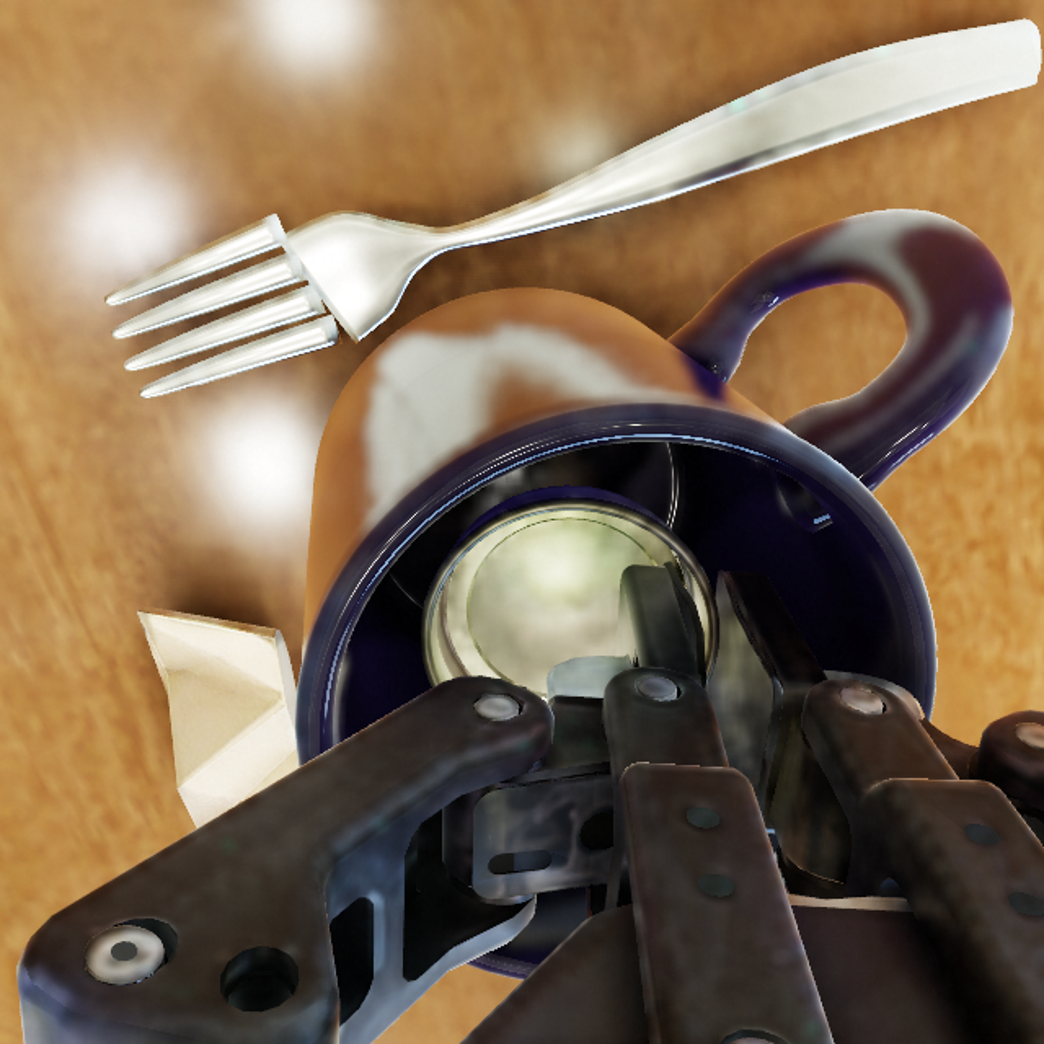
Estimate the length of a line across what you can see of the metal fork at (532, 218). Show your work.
Actual span: about 17.9 cm
Opposite edges: (112, 334), (1037, 79)
Apparent span = sqrt((1037 - 112)^2 + (334 - 79)^2) = 960 px
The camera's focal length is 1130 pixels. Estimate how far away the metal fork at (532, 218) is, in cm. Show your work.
Distance = focal length * actual span / apparent span = 1130 * 17.9 / 960 = 21.1 cm
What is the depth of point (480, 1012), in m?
0.276
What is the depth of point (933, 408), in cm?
14.3
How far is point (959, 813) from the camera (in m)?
0.100
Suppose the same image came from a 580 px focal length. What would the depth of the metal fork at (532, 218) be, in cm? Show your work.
Distance = focal length * actual span / apparent span = 580 * 17.9 / 960 = 10.8 cm
